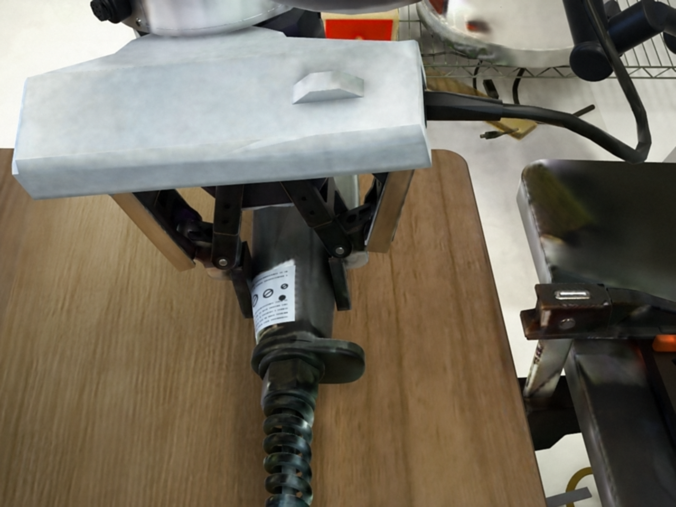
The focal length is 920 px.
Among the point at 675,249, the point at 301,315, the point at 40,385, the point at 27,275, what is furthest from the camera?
the point at 675,249

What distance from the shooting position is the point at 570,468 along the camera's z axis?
1.280m

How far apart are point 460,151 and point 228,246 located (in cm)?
136.7

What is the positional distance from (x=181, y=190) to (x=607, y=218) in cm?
27.2

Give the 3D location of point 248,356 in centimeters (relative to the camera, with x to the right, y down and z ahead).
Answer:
(-4.8, 5.6, 49.9)

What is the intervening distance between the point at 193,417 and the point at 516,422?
166 mm

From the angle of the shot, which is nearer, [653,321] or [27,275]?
[653,321]

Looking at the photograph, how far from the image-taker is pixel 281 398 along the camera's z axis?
1.340 ft

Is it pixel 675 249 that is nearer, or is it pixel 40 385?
pixel 40 385

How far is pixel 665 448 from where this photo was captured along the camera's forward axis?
0.465m

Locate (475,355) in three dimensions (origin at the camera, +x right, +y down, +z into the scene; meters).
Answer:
(0.076, 0.056, 0.507)

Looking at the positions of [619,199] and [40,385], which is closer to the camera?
[40,385]

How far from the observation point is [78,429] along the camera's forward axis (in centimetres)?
46.2

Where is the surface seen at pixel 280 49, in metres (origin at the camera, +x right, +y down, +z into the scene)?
(-0.019, -0.067, 0.302)

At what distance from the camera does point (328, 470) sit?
1.483 ft

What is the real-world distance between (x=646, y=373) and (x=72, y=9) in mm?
1820

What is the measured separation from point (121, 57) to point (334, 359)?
0.178 metres

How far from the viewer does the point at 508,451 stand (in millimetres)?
464

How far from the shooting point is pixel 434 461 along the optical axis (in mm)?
458

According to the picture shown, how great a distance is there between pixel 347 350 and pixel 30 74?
1.619 metres

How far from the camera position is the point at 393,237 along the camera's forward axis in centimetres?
43.0

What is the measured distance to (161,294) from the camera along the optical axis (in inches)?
20.76

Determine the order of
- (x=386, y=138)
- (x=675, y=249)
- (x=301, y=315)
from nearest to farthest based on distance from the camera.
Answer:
(x=386, y=138) → (x=301, y=315) → (x=675, y=249)
